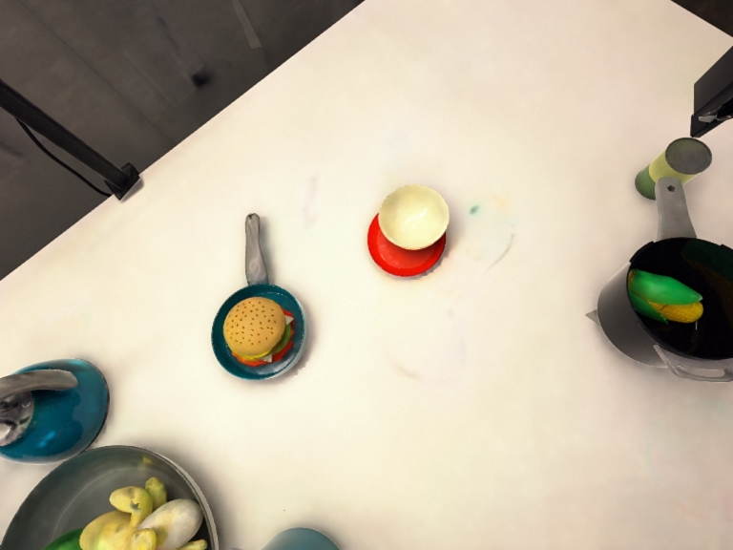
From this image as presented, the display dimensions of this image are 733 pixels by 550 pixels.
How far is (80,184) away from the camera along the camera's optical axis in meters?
1.017

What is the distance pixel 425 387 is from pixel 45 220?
111.5 centimetres

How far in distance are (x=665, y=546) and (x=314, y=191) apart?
0.536 m

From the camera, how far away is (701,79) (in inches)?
11.42

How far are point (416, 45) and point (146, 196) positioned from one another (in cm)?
44.7

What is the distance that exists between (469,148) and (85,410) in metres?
0.565

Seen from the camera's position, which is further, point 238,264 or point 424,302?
point 238,264

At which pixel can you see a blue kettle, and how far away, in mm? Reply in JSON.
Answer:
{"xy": [80, 392], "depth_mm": 448}

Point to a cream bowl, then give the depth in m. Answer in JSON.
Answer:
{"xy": [407, 219], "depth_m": 0.478}

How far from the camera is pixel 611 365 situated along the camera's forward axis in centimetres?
41.5

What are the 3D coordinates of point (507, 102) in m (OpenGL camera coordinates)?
(0.188, 0.231, -0.516)

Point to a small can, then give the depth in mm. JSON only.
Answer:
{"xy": [694, 157], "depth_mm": 401}

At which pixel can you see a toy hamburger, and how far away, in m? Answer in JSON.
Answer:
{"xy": [269, 331], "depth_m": 0.412}

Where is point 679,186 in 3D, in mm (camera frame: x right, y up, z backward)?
(314, 89, -387)

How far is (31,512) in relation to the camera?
43.2 centimetres

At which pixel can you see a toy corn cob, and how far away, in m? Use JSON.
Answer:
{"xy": [675, 299], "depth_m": 0.379}

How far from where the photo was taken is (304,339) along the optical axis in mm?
449

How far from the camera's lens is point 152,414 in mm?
468

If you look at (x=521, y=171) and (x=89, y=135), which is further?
(x=89, y=135)

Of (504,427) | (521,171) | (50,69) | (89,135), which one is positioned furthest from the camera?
(89,135)

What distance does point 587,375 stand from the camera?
415 mm

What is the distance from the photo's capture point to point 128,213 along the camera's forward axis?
551 millimetres
